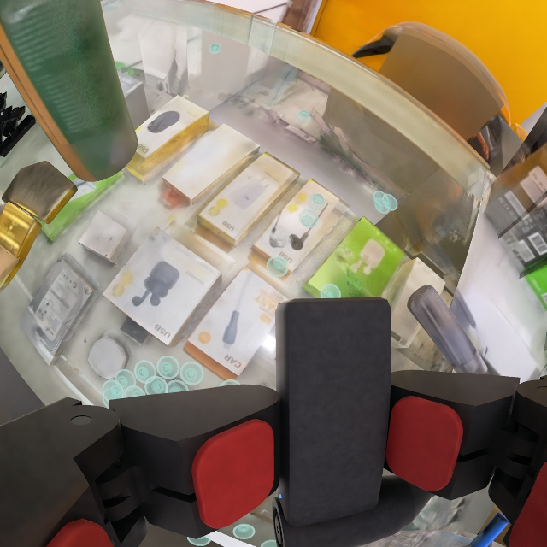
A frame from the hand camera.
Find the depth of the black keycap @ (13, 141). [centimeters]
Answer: 14.7 centimeters
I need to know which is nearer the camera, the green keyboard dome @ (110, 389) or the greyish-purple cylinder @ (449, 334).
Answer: the green keyboard dome
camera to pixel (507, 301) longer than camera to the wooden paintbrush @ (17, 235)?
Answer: yes
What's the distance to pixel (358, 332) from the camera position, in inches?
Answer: 3.3 inches
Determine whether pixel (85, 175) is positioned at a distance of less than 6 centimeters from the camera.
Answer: no
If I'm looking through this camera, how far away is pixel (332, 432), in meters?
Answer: 0.077 meters
